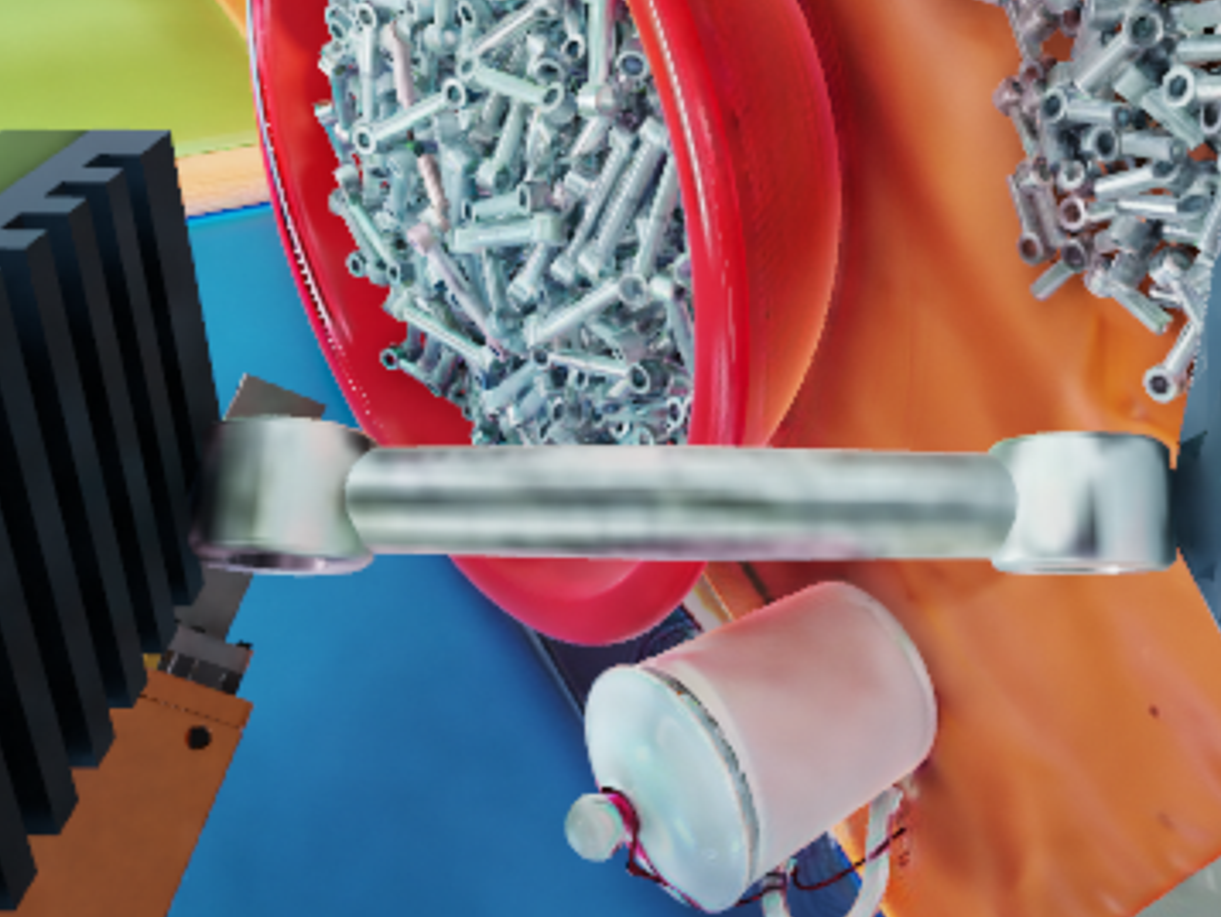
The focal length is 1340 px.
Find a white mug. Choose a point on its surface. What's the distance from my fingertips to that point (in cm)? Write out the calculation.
Where the fingertips would meet: at (692, 347), depth ≈ 7.4 cm
White mug: at (825, 662), depth ≈ 48.3 cm
Ahead = object depth - fingertip depth = 48.3 - 7.4 = 40.9 cm
Right of the fingertips ≈ 3.4 cm
Down from the fingertips ≈ 11.2 cm
Total distance = sqrt(ahead^2 + right^2 + down^2) = sqrt(40.9^2 + 3.4^2 + 11.2^2) = 42.5 cm
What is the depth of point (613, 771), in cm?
47.4
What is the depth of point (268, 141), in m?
0.598
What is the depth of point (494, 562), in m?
0.541
